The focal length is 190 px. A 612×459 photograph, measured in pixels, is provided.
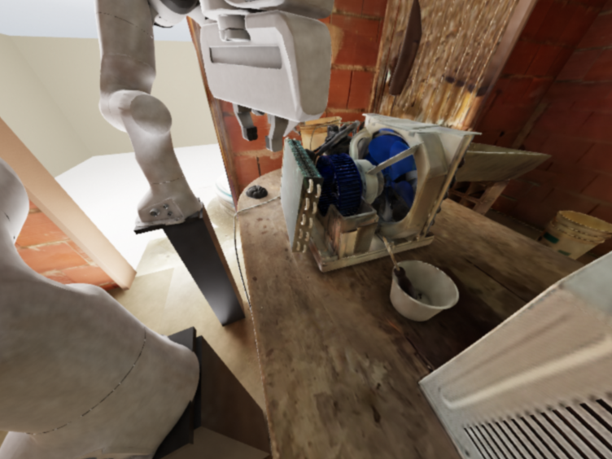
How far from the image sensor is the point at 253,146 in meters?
1.156

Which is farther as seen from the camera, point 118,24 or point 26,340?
point 118,24

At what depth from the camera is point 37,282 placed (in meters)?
0.125

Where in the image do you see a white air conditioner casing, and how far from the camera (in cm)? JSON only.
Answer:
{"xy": [572, 313], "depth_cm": 13.6}

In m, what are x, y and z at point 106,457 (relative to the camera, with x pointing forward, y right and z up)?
(0.223, -0.238, -0.272)

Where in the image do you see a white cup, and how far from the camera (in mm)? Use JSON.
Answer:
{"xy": [439, 289], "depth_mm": 403}

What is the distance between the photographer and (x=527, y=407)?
17.5cm

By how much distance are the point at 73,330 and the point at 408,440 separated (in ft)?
1.356

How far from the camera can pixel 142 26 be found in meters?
0.465

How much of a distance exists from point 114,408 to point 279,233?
484 millimetres

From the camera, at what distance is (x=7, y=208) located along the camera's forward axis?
137mm

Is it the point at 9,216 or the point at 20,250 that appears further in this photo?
the point at 20,250

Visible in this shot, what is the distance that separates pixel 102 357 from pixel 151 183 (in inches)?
23.96

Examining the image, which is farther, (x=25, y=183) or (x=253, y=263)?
(x=25, y=183)

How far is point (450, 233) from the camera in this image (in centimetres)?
62.0

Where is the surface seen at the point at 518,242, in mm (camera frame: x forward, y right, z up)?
(578, 652, -42)

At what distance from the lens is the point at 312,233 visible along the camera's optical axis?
0.591 m

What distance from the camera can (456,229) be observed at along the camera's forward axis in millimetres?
633

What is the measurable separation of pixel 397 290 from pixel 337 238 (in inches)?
6.70

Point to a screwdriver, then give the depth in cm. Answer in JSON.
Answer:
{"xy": [397, 272], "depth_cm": 37.0}
